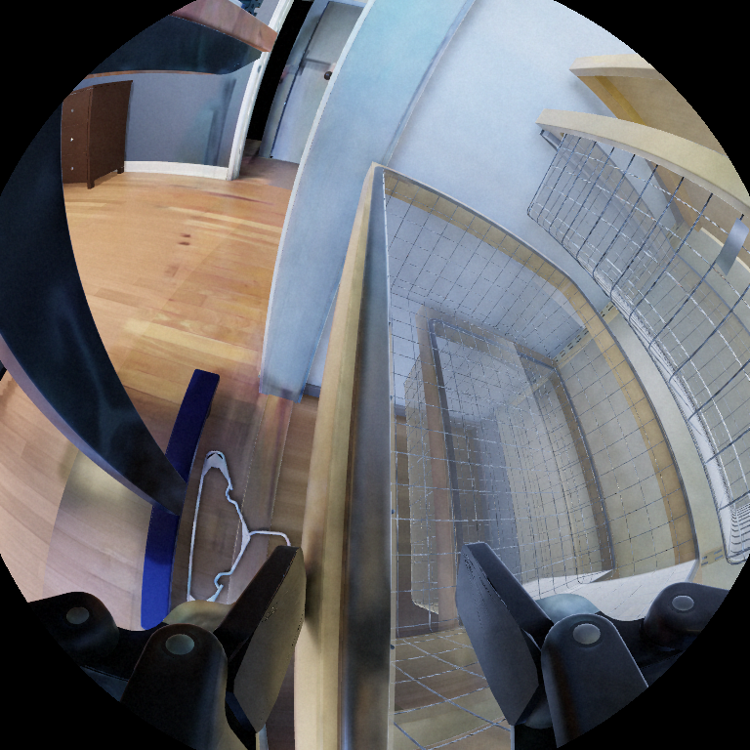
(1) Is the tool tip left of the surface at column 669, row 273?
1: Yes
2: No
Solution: 1
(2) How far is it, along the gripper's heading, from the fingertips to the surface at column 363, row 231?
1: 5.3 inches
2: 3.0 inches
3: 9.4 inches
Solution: 2
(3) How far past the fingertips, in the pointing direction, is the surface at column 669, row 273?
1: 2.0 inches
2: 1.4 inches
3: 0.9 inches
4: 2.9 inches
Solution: 1
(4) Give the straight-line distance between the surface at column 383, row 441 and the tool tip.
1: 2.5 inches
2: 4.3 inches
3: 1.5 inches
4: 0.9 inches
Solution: 3
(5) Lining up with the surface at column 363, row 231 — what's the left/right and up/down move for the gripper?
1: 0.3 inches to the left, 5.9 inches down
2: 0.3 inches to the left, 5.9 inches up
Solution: 2
